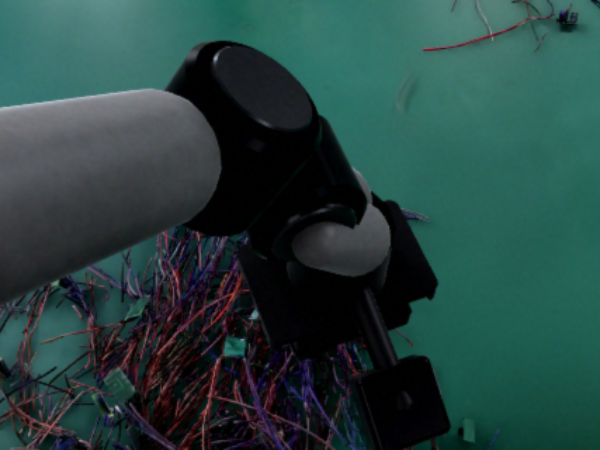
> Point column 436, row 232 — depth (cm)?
76.7
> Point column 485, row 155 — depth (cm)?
82.9
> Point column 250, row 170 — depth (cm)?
34.5
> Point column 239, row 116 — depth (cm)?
34.0
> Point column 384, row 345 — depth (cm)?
46.8
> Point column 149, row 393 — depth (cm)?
65.9
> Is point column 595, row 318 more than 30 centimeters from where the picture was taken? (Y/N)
Y.
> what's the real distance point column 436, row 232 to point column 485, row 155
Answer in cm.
10.9
